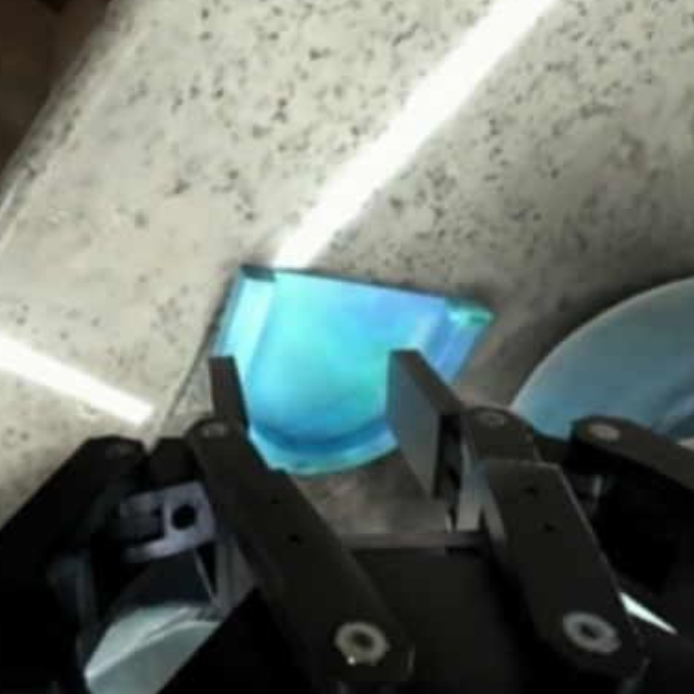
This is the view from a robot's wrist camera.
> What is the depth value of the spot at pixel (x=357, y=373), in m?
0.308 m
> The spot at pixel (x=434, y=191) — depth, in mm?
266 mm
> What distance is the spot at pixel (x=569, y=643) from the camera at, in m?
0.078 m
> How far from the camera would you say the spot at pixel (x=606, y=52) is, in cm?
25.6 cm
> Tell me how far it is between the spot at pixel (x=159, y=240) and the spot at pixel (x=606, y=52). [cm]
17.7 cm
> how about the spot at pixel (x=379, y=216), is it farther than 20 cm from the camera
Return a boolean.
True
